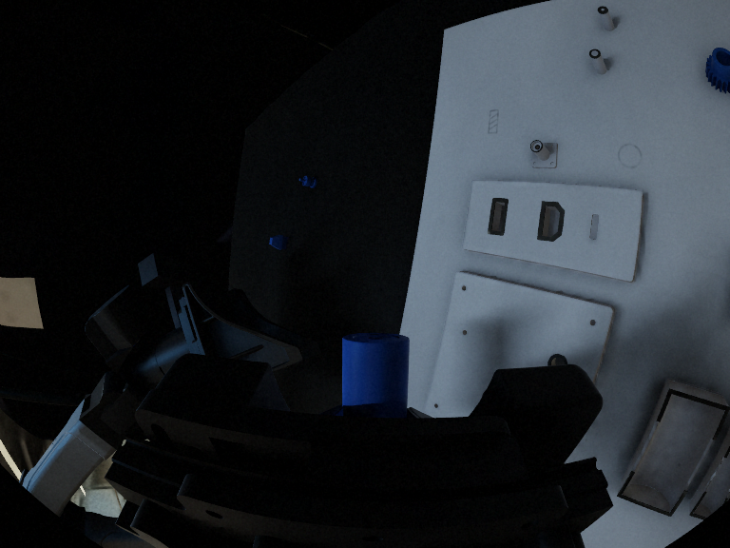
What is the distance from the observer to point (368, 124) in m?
0.325

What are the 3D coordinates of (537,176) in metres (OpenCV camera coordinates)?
(0.111, -0.063, 0.178)

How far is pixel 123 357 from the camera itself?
0.250 meters

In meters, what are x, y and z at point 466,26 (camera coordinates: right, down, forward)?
(0.091, -0.222, 0.215)

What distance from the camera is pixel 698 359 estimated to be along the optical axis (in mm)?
95

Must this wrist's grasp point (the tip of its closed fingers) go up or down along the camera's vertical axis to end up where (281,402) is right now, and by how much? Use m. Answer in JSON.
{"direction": "up", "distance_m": 0.046}

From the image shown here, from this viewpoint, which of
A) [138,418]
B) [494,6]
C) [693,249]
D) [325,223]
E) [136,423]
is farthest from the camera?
[325,223]

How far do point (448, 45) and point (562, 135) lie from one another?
0.147 m

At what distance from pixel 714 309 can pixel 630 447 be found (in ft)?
0.292

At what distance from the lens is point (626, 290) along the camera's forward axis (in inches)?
5.24

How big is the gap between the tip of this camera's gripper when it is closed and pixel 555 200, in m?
0.158

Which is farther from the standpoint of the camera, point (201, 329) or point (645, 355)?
point (201, 329)

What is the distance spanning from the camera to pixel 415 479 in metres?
0.034

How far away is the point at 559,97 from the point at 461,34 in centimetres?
12.1

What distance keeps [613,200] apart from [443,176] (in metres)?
0.133

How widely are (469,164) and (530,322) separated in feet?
0.402

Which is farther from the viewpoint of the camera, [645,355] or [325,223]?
[325,223]

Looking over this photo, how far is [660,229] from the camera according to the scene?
0.387 feet

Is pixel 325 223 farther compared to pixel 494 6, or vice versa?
pixel 325 223

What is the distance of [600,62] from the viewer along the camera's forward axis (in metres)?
0.125

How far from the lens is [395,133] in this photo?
0.291 metres

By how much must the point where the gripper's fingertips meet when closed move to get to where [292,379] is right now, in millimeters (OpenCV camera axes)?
(-107, 77, 271)

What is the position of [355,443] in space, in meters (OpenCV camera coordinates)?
(-0.001, 0.023, 0.039)

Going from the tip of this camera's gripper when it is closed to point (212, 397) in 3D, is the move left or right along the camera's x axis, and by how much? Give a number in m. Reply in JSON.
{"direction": "left", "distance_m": 0.028}

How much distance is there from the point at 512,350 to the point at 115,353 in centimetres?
35.5

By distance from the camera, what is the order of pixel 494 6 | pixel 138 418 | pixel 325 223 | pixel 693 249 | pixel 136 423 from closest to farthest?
pixel 138 418, pixel 693 249, pixel 494 6, pixel 136 423, pixel 325 223

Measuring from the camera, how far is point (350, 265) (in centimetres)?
33.5
